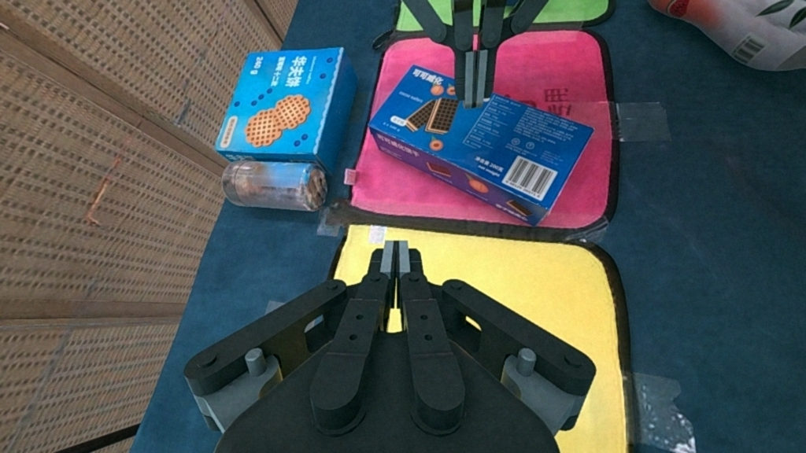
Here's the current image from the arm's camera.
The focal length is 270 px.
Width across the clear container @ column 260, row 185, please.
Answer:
5.5 cm
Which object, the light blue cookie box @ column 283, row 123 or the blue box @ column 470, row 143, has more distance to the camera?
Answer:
the light blue cookie box
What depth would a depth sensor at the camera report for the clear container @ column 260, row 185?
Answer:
31.6 cm
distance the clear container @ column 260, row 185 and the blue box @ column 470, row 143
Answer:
23.8 cm
